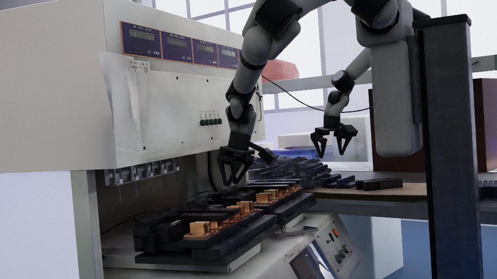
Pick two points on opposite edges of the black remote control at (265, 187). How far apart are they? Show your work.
Actual size ≈ 15.5 cm
Edge pixels: (242, 188), (289, 187)
Size in the image = √((289 - 242)² + (188 - 187)²) = 47 px
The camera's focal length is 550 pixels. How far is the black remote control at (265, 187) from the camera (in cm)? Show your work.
Depth = focal length × actual size / size in the image = 550 × 15.5 / 47 = 181.4 cm
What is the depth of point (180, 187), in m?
2.031
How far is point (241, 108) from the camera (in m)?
1.389
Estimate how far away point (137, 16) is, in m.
1.276
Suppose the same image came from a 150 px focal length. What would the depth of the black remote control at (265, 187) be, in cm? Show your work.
Depth = focal length × actual size / size in the image = 150 × 15.5 / 47 = 49.5 cm
